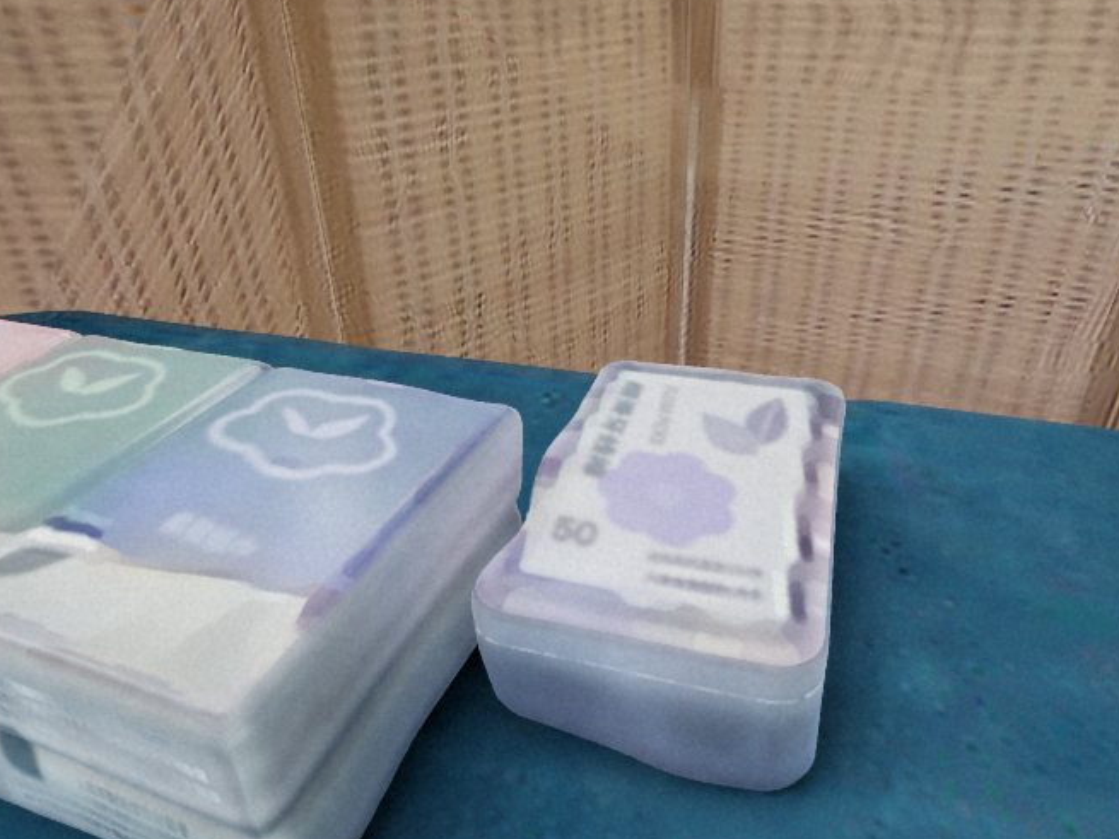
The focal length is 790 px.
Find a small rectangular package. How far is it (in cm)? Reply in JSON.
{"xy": [697, 672], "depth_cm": 11.8}
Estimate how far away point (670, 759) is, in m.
0.129
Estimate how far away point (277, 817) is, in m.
0.101
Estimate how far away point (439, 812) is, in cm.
12.8
